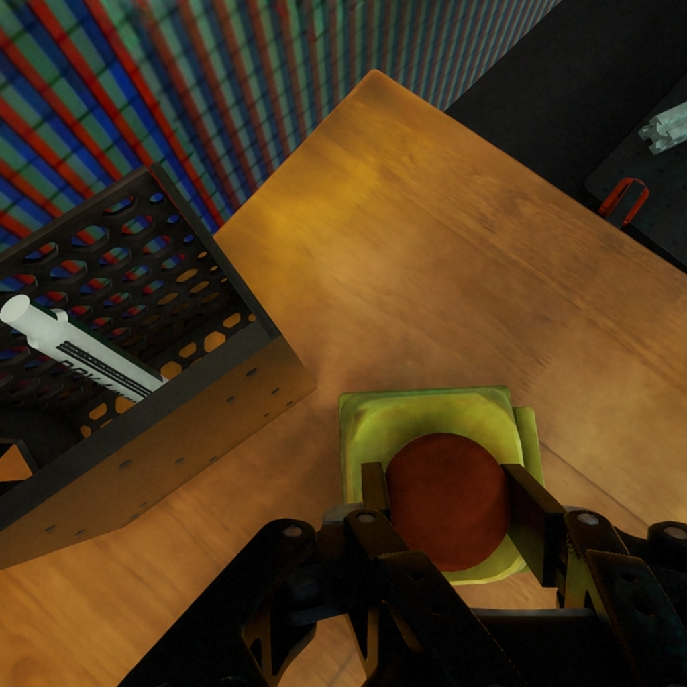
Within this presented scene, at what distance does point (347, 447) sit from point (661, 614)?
0.378ft

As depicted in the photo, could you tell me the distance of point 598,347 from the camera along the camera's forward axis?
10.84 inches

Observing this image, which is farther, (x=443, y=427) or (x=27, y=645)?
(x=27, y=645)

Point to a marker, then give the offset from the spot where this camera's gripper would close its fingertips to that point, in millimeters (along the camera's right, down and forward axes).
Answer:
(52,331), offset (-139, -56, 0)

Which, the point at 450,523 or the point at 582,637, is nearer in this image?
the point at 582,637

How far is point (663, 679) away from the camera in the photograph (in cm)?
6.4

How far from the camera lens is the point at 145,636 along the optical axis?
24.6cm

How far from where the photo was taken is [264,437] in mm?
268

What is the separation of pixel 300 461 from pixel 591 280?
212 mm

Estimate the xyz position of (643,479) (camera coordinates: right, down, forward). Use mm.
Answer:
(171, 77, 258)

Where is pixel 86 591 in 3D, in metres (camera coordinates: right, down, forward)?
(-0.143, 0.137, 0.251)

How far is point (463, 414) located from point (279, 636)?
4.13 inches

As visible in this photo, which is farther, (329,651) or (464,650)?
(329,651)

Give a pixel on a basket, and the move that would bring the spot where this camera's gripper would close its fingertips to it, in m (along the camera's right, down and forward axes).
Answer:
(200, 404), offset (-0.081, -0.032, -0.015)

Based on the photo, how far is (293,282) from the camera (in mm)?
289

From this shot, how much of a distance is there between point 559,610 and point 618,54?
566 millimetres

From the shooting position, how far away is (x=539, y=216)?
29.5 cm

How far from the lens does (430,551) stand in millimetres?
145

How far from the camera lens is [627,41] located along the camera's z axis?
46.8 centimetres
